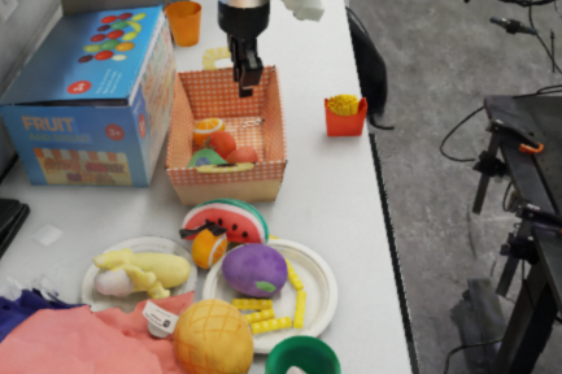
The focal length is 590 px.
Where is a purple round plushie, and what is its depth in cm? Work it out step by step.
Pixel: (266, 278)
Opposite edges: (221, 270), (288, 270)
Size in pixels = 288 - 221 = 67 px
True size ≈ 8.7 cm
Distance from the camera = focal length · true size / size in pixels = 590 · 8.7 / 67 = 76.6 cm
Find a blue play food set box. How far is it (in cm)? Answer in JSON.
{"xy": [105, 98], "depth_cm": 85.0}
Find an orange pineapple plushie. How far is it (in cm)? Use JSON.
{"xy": [209, 352], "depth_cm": 64.1}
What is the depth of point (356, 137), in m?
1.046
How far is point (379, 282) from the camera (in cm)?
80.4
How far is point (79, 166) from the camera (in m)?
0.937
